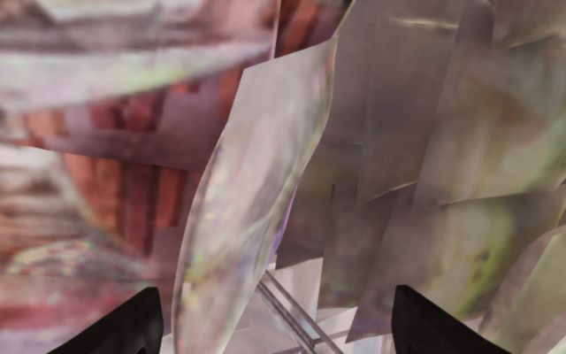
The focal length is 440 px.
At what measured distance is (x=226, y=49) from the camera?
129 millimetres

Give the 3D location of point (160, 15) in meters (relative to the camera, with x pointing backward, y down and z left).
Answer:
(-0.116, -0.043, 0.032)

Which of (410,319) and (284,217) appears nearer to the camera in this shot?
(410,319)

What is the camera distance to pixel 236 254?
0.13 m

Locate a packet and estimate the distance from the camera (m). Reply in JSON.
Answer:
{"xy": [233, 253], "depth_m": 0.125}

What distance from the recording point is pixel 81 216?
145mm

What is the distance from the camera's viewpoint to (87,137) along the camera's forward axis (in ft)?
0.43

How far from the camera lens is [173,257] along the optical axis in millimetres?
174

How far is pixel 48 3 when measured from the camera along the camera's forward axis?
0.344ft

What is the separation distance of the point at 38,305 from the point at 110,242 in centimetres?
3.9

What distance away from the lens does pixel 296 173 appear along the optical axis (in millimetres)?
151

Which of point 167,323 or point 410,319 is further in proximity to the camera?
point 167,323

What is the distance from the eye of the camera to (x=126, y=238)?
157 mm

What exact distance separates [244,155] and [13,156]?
0.07 metres

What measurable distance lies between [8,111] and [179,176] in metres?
0.06

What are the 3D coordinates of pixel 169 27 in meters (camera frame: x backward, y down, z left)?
(-0.118, -0.040, 0.031)

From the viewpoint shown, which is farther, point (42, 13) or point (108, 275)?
point (108, 275)
